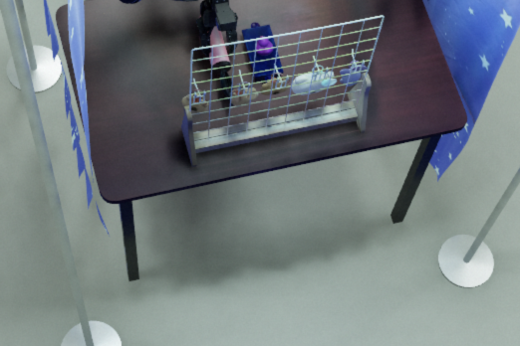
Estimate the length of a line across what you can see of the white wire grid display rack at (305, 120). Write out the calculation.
Real size: about 47.3 cm
Edge pixels: (184, 109), (369, 76)
Size in the image = sqrt((369 - 184)^2 + (109 - 76)^2) = 188 px
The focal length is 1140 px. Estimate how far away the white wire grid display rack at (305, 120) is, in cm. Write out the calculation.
Distance = focal length * real size / size in the image = 1140 * 47.3 / 188 = 286.8 cm
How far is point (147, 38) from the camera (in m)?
3.052
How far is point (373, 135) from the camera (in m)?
2.990
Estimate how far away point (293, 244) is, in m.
3.621
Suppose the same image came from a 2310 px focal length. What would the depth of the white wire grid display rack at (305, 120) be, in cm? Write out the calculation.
Distance = focal length * real size / size in the image = 2310 * 47.3 / 188 = 581.2 cm
